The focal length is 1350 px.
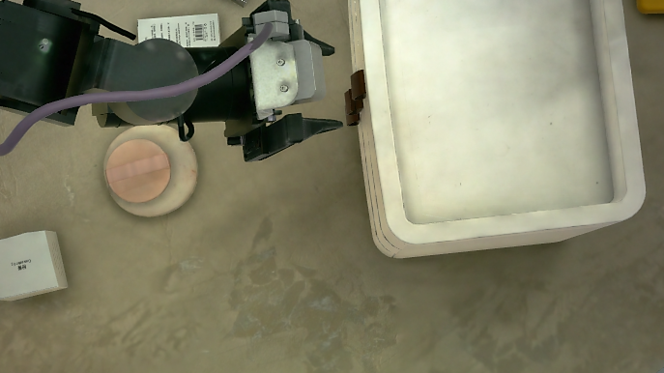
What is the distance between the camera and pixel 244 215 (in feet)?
4.215

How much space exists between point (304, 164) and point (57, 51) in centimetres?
38.2

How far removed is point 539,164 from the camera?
1.050 metres

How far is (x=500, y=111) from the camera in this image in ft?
3.456

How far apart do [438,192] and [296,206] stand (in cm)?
26.6

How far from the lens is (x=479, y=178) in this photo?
104.8 cm

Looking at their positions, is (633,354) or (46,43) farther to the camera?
(633,354)

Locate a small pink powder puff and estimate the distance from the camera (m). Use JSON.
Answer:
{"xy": [132, 175], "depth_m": 1.264}

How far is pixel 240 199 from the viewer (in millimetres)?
1286

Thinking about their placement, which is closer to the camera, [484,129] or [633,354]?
[484,129]

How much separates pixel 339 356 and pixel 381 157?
298 mm

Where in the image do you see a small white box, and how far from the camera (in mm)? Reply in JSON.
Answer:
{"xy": [17, 255], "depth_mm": 1230}

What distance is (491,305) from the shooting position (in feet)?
4.192

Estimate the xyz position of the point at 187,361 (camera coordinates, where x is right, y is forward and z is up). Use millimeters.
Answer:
(-137, 1271, -166)

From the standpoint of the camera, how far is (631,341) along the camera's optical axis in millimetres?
1275

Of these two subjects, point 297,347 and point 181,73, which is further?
point 297,347

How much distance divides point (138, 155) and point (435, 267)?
0.300 meters

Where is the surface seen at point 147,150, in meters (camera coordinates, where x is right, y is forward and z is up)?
(-0.174, 1.267, 0.034)

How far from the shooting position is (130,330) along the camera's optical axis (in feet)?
4.179
